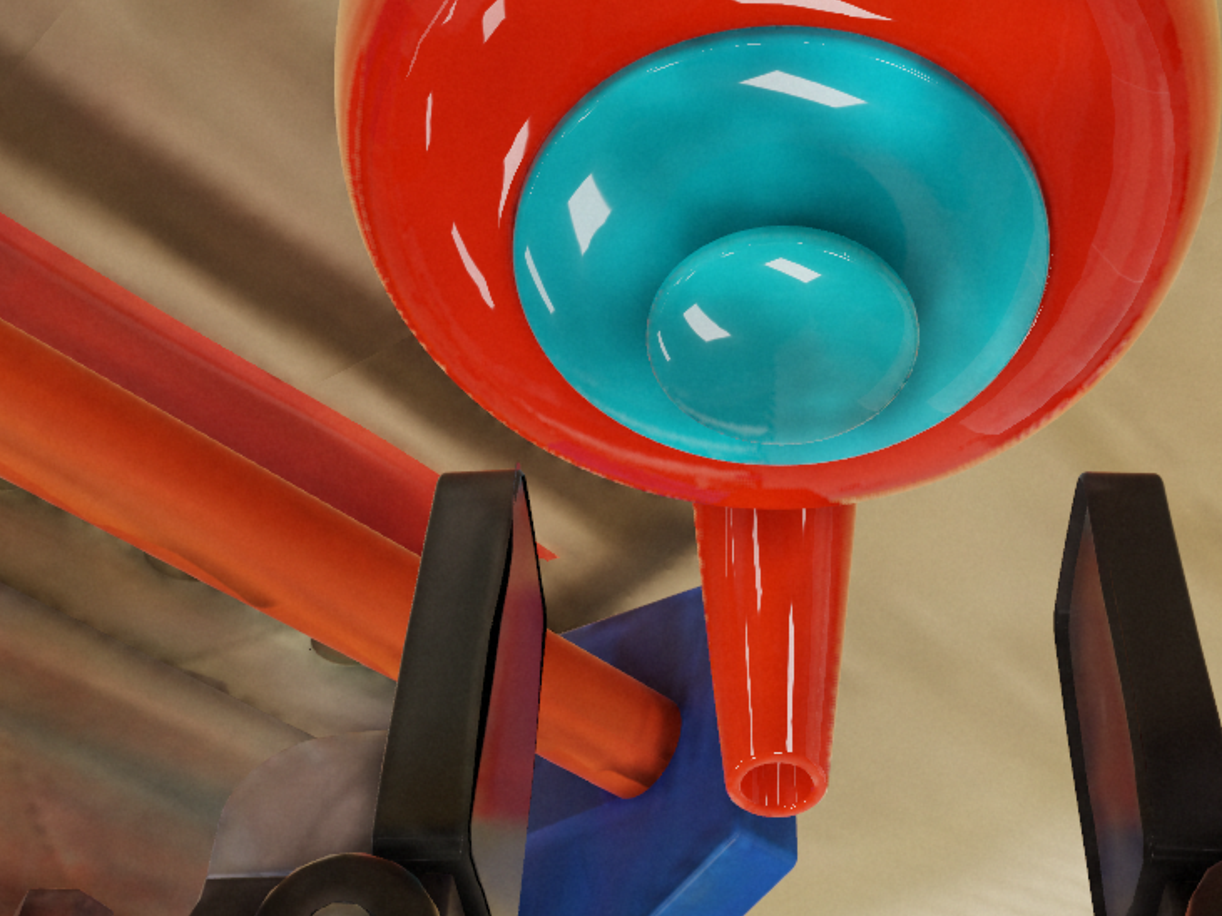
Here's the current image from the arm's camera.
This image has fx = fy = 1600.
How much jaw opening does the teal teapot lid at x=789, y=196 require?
2 in.
